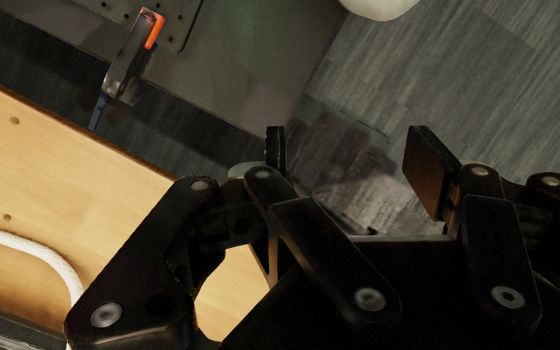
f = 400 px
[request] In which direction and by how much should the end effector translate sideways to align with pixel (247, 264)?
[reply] Left: 6.5 centimeters
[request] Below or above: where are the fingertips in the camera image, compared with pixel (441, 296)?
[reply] Above
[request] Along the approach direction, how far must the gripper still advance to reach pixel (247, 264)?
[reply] 28.7 centimeters
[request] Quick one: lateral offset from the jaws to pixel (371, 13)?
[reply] Right: 6.5 centimeters
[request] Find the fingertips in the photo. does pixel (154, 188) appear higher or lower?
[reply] Lower
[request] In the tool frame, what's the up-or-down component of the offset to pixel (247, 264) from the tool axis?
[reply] Down: 32.7 centimeters
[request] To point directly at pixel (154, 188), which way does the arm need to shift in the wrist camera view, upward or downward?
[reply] Down
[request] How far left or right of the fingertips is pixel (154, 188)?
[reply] Left: 18.6 centimeters
